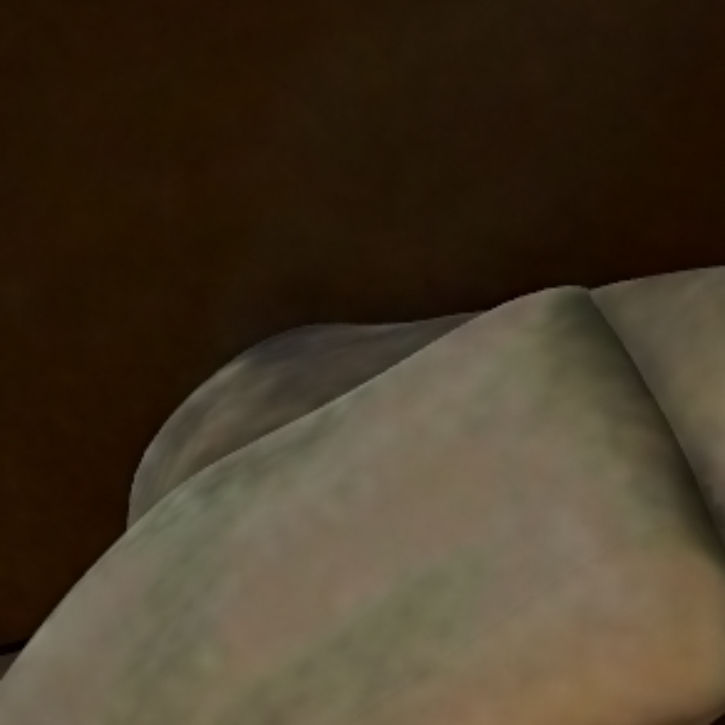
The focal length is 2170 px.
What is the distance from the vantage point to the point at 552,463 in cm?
23.5

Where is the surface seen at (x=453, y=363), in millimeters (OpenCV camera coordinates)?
(11, 0, 259)

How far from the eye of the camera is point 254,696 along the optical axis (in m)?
0.232

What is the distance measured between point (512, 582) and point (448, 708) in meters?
0.015

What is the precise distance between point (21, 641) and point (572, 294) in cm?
17.0

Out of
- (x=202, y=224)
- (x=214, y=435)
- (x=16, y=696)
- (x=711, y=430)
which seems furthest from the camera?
(x=202, y=224)

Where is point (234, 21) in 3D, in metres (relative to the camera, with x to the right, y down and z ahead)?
(-0.018, -0.048, 0.302)

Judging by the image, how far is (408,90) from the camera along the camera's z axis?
11.89 inches

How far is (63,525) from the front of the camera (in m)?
0.374

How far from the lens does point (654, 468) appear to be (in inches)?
9.07

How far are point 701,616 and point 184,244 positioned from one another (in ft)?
0.451

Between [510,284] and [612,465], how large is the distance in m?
0.090

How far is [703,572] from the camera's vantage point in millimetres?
218

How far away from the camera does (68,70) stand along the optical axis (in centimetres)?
31.5

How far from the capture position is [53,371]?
0.353m

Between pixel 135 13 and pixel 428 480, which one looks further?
pixel 135 13

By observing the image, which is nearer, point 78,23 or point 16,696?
point 16,696

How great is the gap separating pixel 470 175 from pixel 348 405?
0.054 meters

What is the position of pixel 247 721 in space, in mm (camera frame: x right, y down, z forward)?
(-12, 38, 230)

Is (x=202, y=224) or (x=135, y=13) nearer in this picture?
(x=135, y=13)

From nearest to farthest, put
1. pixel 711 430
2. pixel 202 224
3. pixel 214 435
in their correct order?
pixel 711 430, pixel 214 435, pixel 202 224

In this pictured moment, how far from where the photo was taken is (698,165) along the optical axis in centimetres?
29.8
